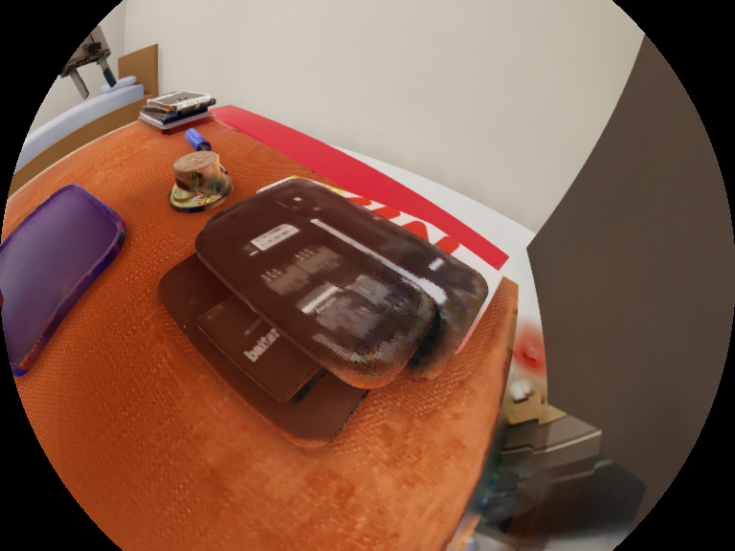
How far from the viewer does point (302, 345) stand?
8.4cm

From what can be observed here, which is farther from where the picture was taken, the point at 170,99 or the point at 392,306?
the point at 170,99

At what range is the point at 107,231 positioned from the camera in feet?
0.36

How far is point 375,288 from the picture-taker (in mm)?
107

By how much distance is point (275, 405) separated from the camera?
8.4cm

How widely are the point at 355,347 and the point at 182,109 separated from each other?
1.218ft

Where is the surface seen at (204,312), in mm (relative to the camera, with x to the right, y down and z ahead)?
(-75, 17, 100)

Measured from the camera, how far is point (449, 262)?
0.464 ft

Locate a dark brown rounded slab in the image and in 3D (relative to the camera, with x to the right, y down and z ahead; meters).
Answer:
(329, 278), at (-0.016, 0.001, 0.105)

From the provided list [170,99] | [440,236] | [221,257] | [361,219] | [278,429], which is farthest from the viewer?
[170,99]

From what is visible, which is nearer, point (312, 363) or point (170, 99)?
point (312, 363)

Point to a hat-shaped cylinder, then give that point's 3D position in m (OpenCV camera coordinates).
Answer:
(203,187), at (-0.113, -0.060, 0.143)

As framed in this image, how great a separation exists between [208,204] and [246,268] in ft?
0.29

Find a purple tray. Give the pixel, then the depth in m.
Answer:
(100,238), 0.104 m

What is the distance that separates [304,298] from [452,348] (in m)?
0.07

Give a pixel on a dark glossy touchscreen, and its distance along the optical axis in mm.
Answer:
(181, 125), 228 mm

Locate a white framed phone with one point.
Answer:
(175, 98)

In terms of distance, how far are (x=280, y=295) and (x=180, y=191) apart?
12.5cm

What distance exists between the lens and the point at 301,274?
0.339 ft

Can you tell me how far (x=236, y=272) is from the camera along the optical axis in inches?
3.77

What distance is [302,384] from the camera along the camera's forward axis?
89mm

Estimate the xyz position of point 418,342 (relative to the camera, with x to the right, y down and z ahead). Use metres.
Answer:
(0.020, 0.026, 0.095)
